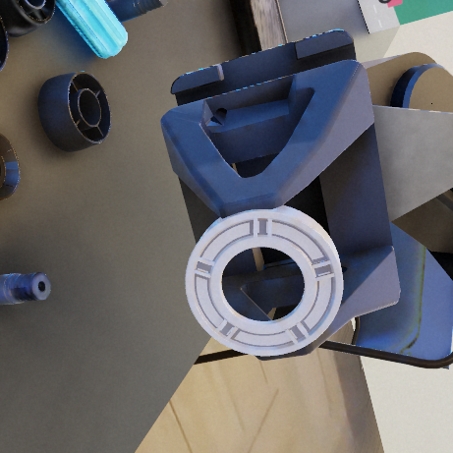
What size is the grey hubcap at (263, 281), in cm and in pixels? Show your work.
Physical span ≈ 3.9 cm
Opposite edges: (186, 295), (341, 269)
Span in pixels = √((341 − 186)² + (295 − 269)²) = 157 px
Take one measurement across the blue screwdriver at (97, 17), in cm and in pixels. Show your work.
Physical span ≈ 2.6 cm
Opposite edges: (78, 33), (110, 7)
Span in pixels = √((110 − 78)² + (33 − 7)²) = 41 px
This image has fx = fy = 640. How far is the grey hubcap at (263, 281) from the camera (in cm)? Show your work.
Distance = focal length × physical span ÷ span in pixels = 640 × 3.9 ÷ 157 = 15.9 cm
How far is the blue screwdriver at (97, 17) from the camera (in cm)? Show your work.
Distance = focal length × physical span ÷ span in pixels = 640 × 2.6 ÷ 41 = 40.6 cm
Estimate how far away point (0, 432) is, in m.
0.353
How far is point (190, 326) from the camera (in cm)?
53.8
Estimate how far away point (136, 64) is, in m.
0.486
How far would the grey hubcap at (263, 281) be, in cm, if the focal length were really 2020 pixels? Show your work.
Distance = focal length × physical span ÷ span in pixels = 2020 × 3.9 ÷ 157 = 50.2 cm
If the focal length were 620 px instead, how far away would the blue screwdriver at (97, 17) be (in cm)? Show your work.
Distance = focal length × physical span ÷ span in pixels = 620 × 2.6 ÷ 41 = 39.3 cm
